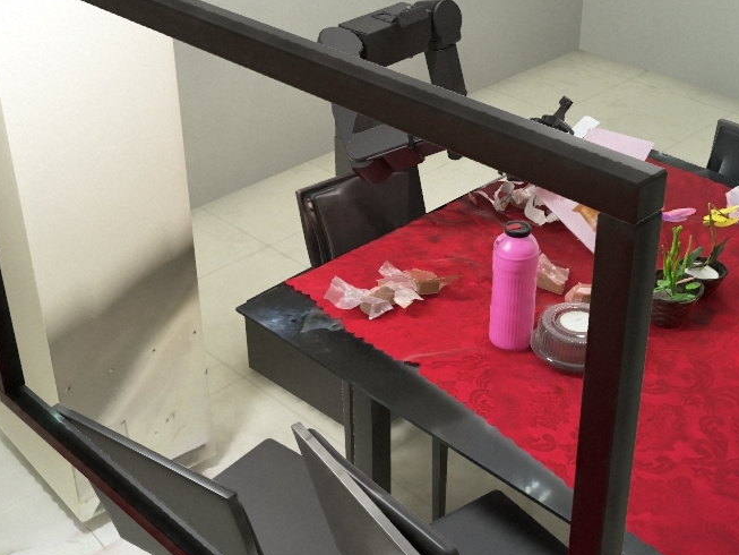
The estimated depth of the spot at pixel (x=96, y=32) from the camera is 2.56 meters.
The estimated depth of the dark woven flower pot @ (x=685, y=291) from the camera is 2.69 meters.
The estimated depth of the spot at pixel (x=251, y=469) from the camera is 2.71 meters.
The estimated depth of the tall pink bottle @ (x=518, y=255) from the camera is 2.46 meters.
